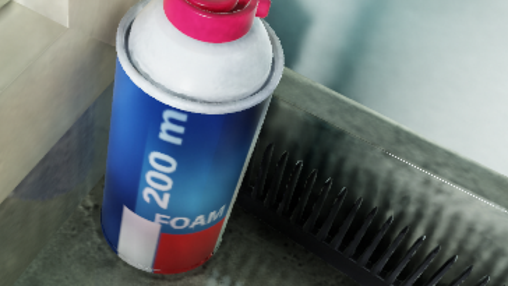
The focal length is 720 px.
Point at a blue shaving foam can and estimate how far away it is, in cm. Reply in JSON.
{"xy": [212, 106], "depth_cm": 25.6}
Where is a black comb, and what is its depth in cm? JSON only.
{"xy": [353, 261], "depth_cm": 35.4}
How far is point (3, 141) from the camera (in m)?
0.245
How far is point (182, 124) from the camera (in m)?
0.265
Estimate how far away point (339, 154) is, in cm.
33.1
